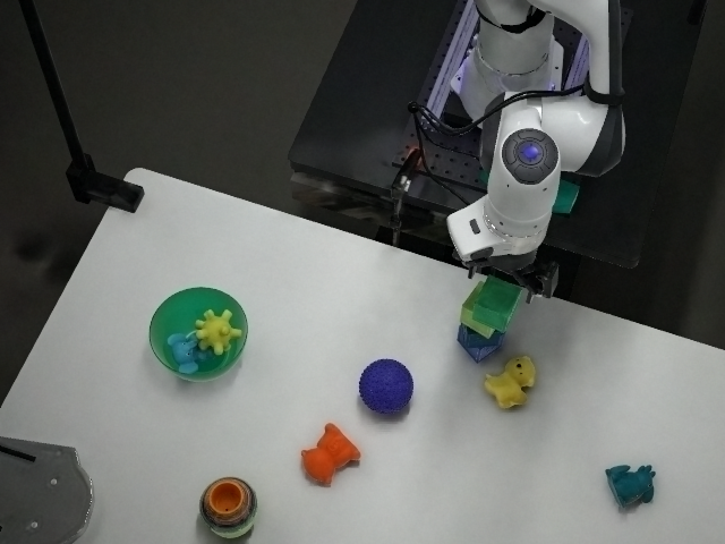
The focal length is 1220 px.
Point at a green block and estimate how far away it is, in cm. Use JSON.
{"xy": [493, 306], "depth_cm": 178.2}
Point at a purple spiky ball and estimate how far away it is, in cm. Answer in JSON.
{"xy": [384, 383], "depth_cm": 185.8}
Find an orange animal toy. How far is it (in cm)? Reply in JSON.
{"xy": [316, 466], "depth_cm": 184.0}
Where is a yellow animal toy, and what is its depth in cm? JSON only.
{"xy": [503, 385], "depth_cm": 192.0}
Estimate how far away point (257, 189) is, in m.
2.975
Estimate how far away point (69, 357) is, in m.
1.938
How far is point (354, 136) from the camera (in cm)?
203.6
